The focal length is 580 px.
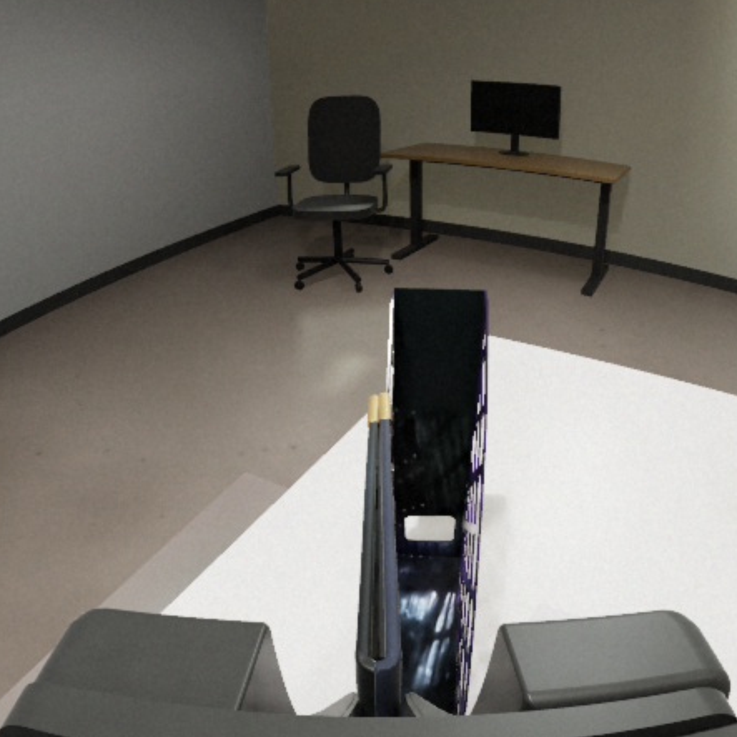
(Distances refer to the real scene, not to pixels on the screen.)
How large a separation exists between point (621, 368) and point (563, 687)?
99.1 centimetres

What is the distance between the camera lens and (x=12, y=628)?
4.260 feet

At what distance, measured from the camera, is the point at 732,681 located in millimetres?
408

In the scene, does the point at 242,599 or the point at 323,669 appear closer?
the point at 323,669

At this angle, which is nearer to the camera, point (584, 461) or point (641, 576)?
point (641, 576)

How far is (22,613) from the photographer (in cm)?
134.9

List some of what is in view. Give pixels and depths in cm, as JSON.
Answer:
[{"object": "black notebook", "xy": [378, 481], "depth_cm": 20.1}]

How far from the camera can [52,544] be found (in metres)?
1.60

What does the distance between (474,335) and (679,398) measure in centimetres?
57.5

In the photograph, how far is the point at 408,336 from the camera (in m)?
0.47

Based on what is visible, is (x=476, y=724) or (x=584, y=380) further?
(x=584, y=380)

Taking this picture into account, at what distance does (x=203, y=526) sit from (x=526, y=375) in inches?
46.66

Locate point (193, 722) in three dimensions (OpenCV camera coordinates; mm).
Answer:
(-13, 25, 34)

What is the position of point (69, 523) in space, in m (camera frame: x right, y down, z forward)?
(-1.001, 0.501, 1.690)

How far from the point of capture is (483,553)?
589 mm

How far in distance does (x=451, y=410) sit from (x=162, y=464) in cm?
170.8

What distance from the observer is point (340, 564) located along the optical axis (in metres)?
0.58

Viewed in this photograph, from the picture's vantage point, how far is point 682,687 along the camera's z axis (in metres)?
0.04
